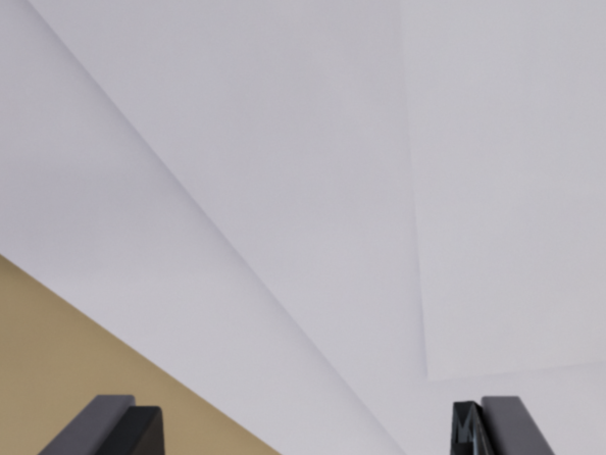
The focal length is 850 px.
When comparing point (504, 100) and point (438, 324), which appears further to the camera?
point (438, 324)

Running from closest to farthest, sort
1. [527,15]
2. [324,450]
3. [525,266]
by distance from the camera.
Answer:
[527,15], [525,266], [324,450]

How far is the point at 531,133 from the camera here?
0.132 meters

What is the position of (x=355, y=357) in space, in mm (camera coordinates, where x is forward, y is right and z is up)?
(159, 10, -25)

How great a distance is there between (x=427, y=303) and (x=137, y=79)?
0.204 feet

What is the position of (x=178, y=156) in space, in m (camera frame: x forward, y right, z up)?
(0.137, -0.020, 0.011)

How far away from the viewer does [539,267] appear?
145 mm

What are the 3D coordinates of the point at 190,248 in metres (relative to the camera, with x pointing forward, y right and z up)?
(0.149, -0.019, -0.004)

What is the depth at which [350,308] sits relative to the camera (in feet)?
0.500

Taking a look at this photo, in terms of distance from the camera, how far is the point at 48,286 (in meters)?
0.153

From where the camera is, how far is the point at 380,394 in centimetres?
16.4

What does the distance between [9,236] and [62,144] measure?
0.068 feet

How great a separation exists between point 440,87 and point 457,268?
0.034m

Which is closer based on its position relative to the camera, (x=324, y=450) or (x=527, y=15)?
(x=527, y=15)

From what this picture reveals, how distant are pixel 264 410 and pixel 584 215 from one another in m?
0.074

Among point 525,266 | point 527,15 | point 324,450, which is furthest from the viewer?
point 324,450

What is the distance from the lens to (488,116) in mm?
131

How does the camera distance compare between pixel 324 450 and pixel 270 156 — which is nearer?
pixel 270 156

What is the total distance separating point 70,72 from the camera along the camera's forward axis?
132 mm

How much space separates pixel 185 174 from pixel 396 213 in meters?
0.035

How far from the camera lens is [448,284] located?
14.8 centimetres

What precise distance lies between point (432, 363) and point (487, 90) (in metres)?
0.055

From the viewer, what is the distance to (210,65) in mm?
128
